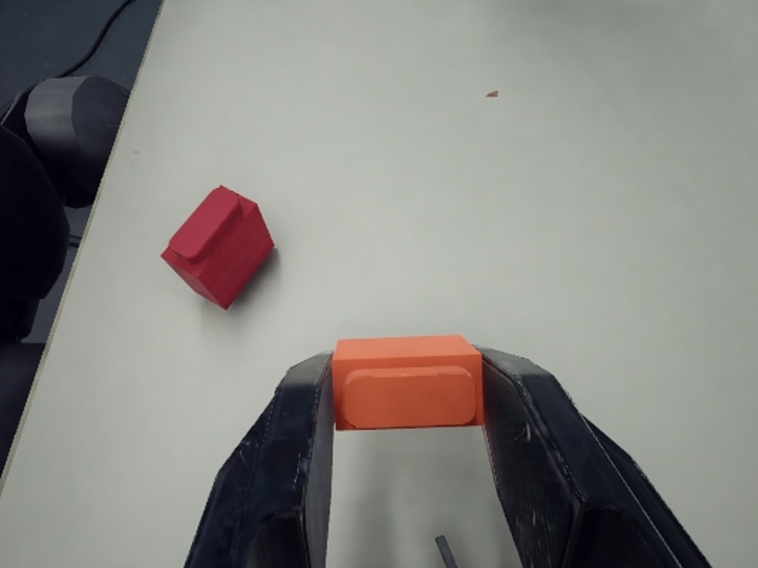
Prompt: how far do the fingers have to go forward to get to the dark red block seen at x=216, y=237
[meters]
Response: I'd say 0.040 meters.

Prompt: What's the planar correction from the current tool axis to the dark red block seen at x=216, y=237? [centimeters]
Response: Go 5.4 centimeters to the left and 1.6 centimeters up.

